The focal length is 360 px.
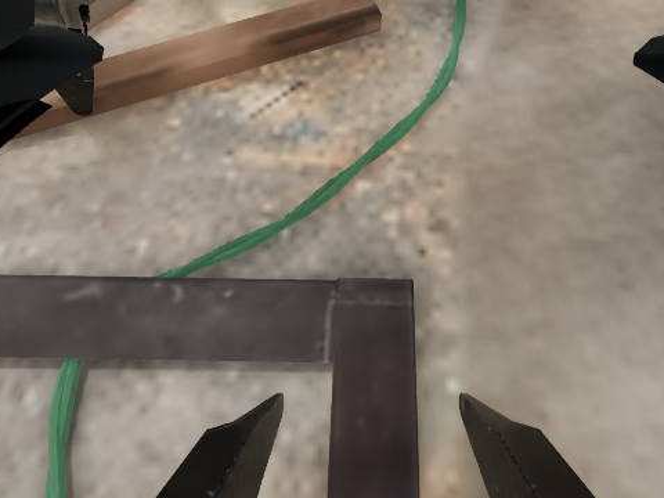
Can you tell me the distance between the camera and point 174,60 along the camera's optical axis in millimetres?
213

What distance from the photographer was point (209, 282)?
172mm

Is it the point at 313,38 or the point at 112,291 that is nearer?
the point at 112,291

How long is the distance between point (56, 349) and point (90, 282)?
0.030 metres

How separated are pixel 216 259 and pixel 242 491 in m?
0.109

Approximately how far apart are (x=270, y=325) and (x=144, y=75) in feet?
0.514

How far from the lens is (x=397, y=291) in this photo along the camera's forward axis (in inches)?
6.19

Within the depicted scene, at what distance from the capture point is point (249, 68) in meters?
0.220

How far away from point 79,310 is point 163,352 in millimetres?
44

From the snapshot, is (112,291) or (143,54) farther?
(143,54)

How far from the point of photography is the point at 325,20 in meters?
0.214

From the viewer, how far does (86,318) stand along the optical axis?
17.1cm

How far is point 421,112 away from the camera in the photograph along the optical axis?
0.197m

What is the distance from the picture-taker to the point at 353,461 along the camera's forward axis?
0.447ft

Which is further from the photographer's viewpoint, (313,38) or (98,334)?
(313,38)

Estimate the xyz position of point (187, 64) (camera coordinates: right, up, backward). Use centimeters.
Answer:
(-7.9, 10.2, -21.1)

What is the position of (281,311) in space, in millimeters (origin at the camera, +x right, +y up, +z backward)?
(-21, -28, -164)
